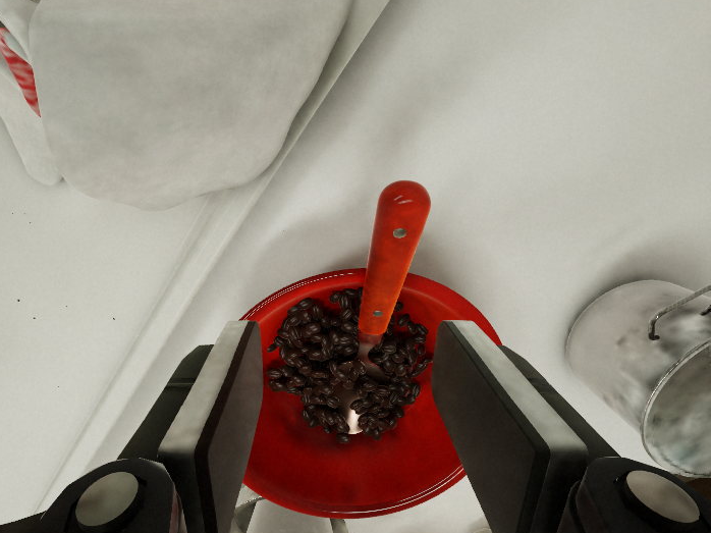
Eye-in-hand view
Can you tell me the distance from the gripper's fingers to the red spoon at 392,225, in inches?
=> 2.1 inches
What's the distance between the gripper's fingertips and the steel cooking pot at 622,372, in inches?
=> 8.1 inches
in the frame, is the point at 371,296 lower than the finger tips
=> no
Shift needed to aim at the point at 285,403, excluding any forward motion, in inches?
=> left by 1.2 inches, down by 4.7 inches
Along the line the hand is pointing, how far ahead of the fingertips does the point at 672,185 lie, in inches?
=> 5.5 inches
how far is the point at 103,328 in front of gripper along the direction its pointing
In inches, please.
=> 4.9 inches
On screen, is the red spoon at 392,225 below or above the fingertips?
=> above
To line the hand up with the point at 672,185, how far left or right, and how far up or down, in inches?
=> right by 8.2 inches, up by 1.0 inches
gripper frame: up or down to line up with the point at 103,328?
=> down
